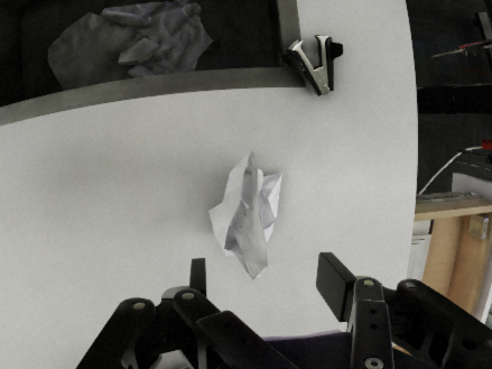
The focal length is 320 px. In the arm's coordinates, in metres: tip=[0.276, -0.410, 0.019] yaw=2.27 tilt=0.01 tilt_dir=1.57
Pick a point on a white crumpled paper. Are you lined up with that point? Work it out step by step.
White crumpled paper: pixel (252, 221)
Spot straight below the gripper: (240, 218)
Error right in the image ≈ 0.008 m
Error up in the image ≈ 0.002 m
Image right, in the arm's axes = (cos(yaw), sin(yaw)) = (cos(2.27), sin(2.27)) = (-0.644, 0.765)
Image up, in the arm's axes = (-sin(yaw), cos(yaw)) = (-0.765, -0.644)
Move = error right · image right + error up · image up = 0.008 · (-0.644, 0.765) + 0.002 · (-0.765, -0.644) = (-0.007, 0.005) m
Target = tip + move = (0.276, -0.410) + (-0.007, 0.005) = (0.269, -0.405) m
Distance to move = √((-0.007)² + 0.005²) = 0.009 m
Lined up (within 0.02 m)? 0.009 < 0.02, so yes
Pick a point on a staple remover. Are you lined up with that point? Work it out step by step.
Staple remover: pixel (317, 79)
Spot straight below the gripper: (240, 218)
Error right in the image ≈ 0.076 m
Error up in the image ≈ 0.120 m
Image right, in the arm's axes = (cos(yaw), sin(yaw)) = (cos(2.27), sin(2.27)) = (-0.644, 0.765)
Image up, in the arm's axes = (-sin(yaw), cos(yaw)) = (-0.765, -0.644)
Move = error right · image right + error up · image up = 0.076 · (-0.644, 0.765) + 0.120 · (-0.765, -0.644) = (-0.141, -0.019) m
Target = tip + move = (0.276, -0.410) + (-0.141, -0.019) = (0.135, -0.429) m
Distance to move = √((-0.141)² + (-0.019)²) = 0.142 m
Lined up (within 0.02 m)? 0.142 ≥ 0.02, so no
